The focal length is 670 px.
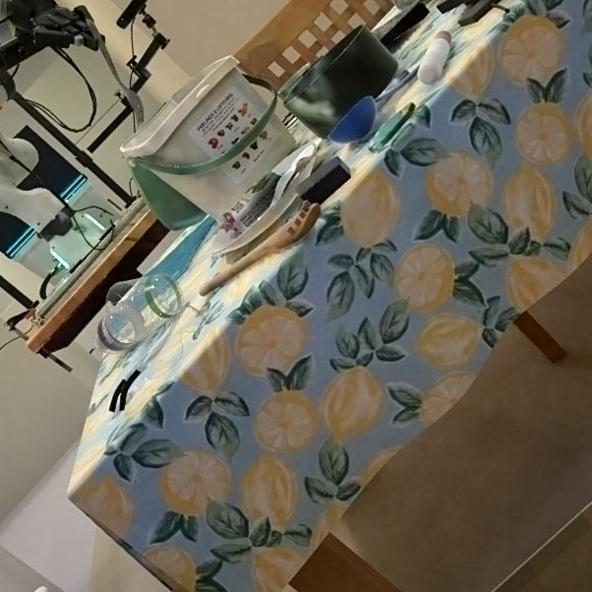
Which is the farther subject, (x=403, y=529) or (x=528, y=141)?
(x=403, y=529)

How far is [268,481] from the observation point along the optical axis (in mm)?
797

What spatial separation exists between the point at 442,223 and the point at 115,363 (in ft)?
1.921

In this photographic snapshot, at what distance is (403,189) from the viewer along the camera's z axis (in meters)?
0.758

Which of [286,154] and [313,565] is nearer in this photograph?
[313,565]

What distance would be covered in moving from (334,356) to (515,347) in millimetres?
978

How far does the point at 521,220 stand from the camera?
77.9 centimetres

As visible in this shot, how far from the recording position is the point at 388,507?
5.239ft

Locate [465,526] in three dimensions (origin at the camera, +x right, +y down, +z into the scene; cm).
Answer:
(33.0, 44.5, 138.1)

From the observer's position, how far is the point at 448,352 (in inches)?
31.32

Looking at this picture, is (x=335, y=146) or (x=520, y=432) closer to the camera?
(x=335, y=146)

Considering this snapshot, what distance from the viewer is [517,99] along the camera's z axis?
0.759m

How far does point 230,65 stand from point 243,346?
635mm

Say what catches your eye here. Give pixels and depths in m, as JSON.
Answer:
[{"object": "wooden utensil", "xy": [301, 222], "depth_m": 0.753}, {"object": "cream bin", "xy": [181, 158], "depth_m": 1.123}]

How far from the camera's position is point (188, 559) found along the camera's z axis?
0.790 meters

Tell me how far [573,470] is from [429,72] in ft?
2.736

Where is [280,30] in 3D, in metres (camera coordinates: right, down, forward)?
(-0.041, -0.697, 1.685)

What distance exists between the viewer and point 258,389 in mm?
775
